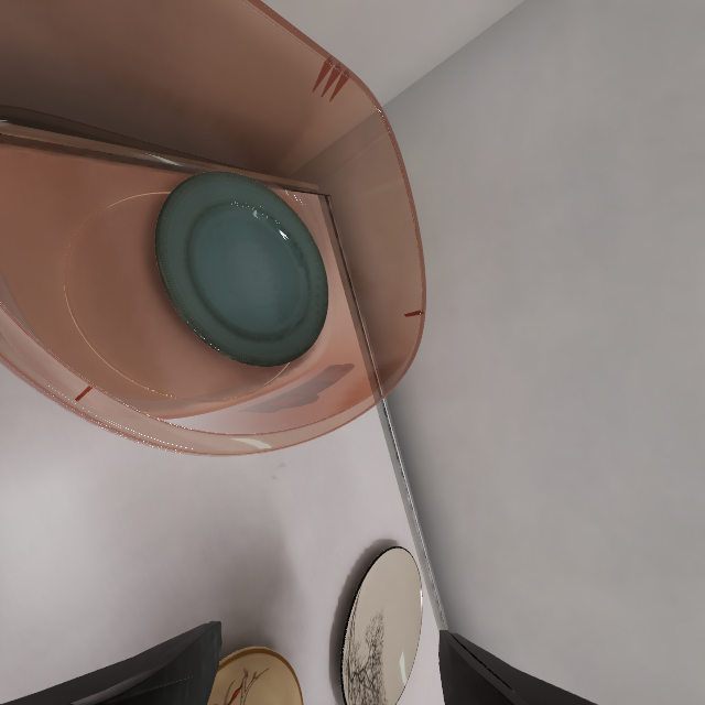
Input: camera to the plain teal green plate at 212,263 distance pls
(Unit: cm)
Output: The camera sees the plain teal green plate at 212,263 at a depth of 34.7 centimetres.
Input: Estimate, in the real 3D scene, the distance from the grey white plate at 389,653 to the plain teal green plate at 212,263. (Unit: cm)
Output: Between the grey white plate at 389,653 and the plain teal green plate at 212,263, the distance is 62.5 centimetres.
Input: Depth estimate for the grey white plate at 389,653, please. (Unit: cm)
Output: The z-distance from the camera to the grey white plate at 389,653 is 49.9 centimetres.
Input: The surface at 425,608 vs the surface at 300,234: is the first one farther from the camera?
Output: Yep
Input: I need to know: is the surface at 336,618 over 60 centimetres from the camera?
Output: Nope
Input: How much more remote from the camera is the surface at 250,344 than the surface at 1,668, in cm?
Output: Behind the surface at 1,668, at a greater camera distance, sits the surface at 250,344, by 15.1 centimetres.
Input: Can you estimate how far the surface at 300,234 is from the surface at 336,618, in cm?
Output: The direct distance between the surface at 336,618 and the surface at 300,234 works out to 53.1 centimetres.
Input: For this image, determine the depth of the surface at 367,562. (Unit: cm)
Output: The camera is separated from the surface at 367,562 by 49.8 centimetres.
